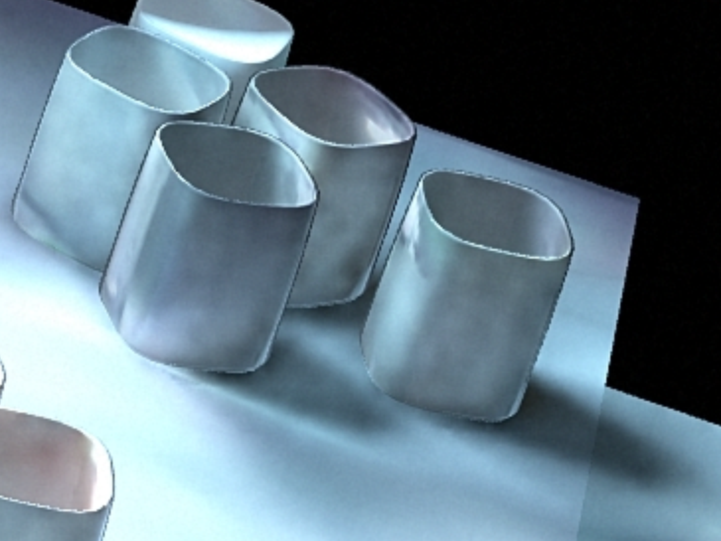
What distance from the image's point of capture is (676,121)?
3635mm

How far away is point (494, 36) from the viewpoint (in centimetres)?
362.4

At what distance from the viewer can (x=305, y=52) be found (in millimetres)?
3648

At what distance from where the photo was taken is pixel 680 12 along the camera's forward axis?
3599mm

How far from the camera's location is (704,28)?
3.602m

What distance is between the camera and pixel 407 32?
11.913 feet

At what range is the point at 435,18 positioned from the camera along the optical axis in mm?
3624

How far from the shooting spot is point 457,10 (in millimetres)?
3619
